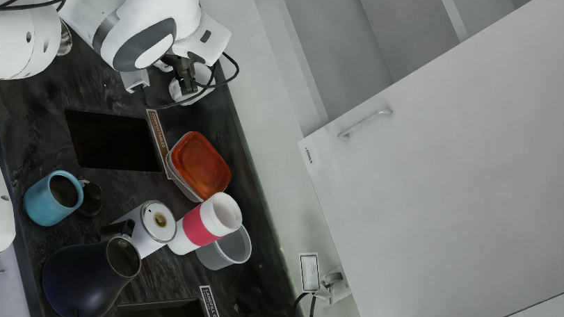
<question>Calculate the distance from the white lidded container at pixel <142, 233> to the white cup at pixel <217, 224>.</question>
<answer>roughly 18 cm</answer>
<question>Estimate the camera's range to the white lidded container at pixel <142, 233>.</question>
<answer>roughly 187 cm</answer>
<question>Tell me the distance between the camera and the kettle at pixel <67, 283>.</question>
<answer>roughly 175 cm</answer>
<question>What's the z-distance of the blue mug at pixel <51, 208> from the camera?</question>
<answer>roughly 179 cm</answer>
